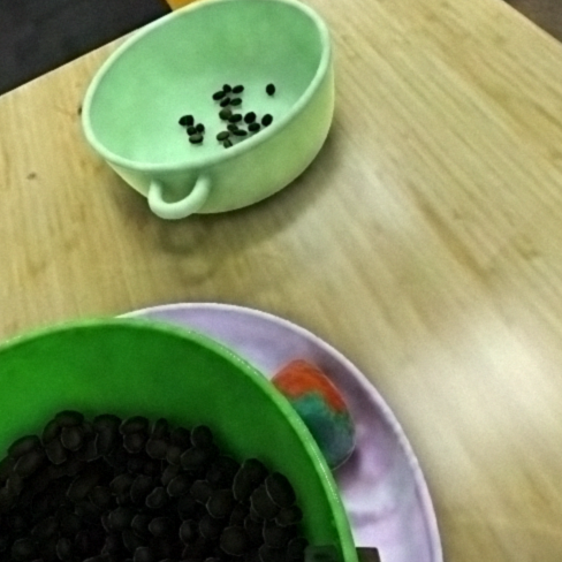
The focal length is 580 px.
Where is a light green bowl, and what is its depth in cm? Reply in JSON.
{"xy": [240, 46], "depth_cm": 40.4}
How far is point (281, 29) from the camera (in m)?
0.382
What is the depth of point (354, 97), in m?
0.379
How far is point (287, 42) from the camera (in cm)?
38.6
